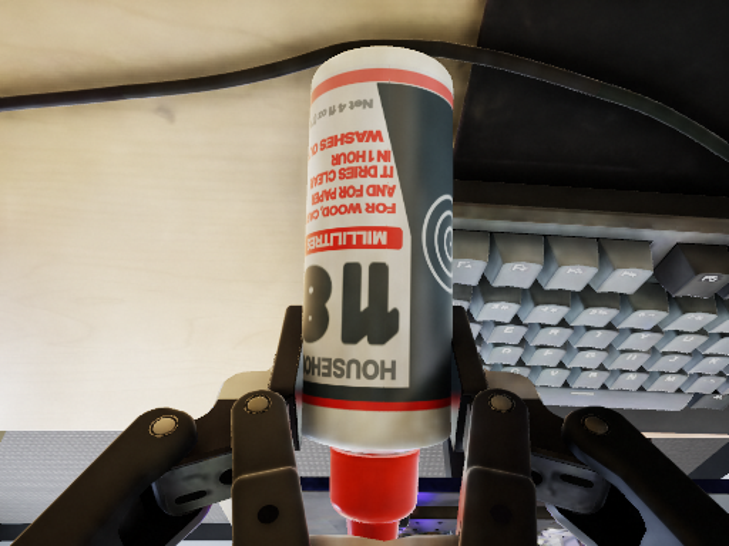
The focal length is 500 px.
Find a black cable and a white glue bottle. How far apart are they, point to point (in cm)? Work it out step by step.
Black cable: pixel (123, 90), depth: about 16.2 cm
White glue bottle: pixel (385, 148), depth: about 12.5 cm
Offset across the image: about 8.7 cm
Depth offset = 16.2 - 12.5 = 3.7 cm
Total distance = sqrt(offset across the image^2 + depth offset^2) = sqrt(8.7^2 + 3.7^2) = 9.5 cm
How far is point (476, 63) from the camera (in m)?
0.15
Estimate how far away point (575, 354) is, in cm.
22.5
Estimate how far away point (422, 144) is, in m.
0.13
